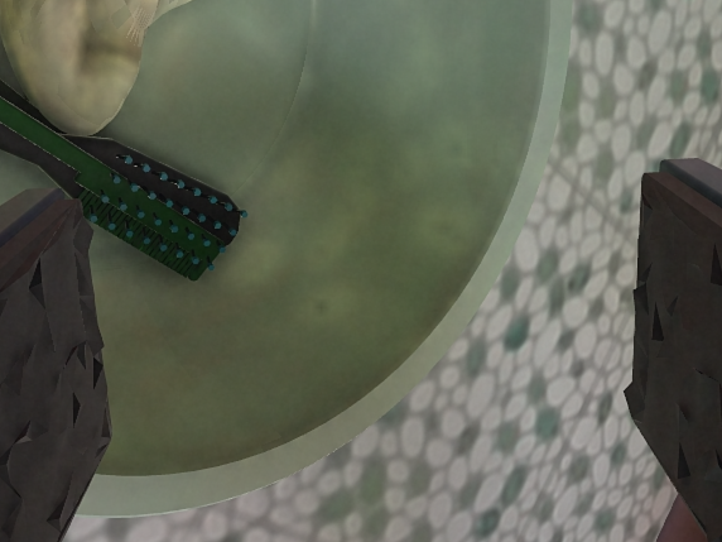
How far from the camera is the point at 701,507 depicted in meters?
0.076

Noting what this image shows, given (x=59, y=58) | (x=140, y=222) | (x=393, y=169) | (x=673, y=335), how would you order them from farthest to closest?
(x=393, y=169) → (x=140, y=222) → (x=59, y=58) → (x=673, y=335)

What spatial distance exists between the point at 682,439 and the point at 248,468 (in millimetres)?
310

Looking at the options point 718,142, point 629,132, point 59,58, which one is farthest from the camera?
point 718,142

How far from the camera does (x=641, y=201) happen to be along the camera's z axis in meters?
0.089

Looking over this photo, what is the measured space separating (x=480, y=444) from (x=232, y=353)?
300 millimetres

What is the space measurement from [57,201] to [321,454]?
323 millimetres

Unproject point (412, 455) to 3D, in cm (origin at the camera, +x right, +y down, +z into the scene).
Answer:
(3.5, 12.5, 64.6)

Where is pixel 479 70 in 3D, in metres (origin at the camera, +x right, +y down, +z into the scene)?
(0.058, -0.098, 0.463)

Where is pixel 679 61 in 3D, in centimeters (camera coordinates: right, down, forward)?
(24.6, -16.2, 73.6)

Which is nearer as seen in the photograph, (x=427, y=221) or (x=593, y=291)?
(x=427, y=221)

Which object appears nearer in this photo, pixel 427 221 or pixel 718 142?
pixel 427 221

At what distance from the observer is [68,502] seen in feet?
0.260

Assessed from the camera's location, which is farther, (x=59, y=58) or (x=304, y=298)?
(x=304, y=298)

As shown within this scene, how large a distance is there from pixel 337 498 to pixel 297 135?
0.243 m

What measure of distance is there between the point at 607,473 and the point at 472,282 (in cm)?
43.8

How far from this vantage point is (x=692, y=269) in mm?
76

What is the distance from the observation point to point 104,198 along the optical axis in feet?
1.367

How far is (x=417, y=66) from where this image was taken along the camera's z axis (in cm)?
49.0

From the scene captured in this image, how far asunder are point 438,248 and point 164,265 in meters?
0.136

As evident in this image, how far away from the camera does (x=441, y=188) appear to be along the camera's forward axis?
1.538 ft

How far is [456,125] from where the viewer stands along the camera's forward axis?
1.550 feet

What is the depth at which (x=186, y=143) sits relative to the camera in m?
0.473
